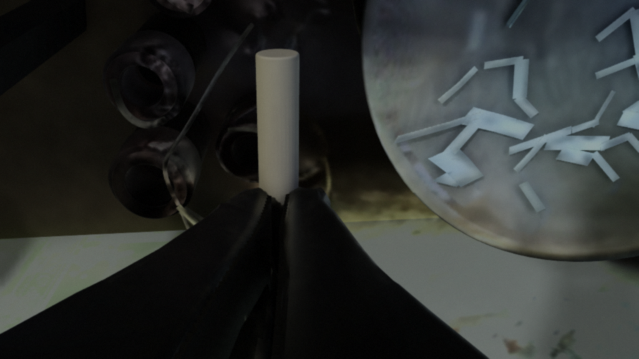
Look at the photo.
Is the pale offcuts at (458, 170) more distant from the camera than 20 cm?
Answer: yes
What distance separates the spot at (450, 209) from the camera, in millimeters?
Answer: roughly 330 mm
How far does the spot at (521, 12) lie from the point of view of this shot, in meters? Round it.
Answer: roughly 0.31 m
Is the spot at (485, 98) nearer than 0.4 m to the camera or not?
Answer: yes
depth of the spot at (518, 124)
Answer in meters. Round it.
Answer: roughly 0.33 m
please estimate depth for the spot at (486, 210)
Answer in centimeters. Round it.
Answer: roughly 34 cm
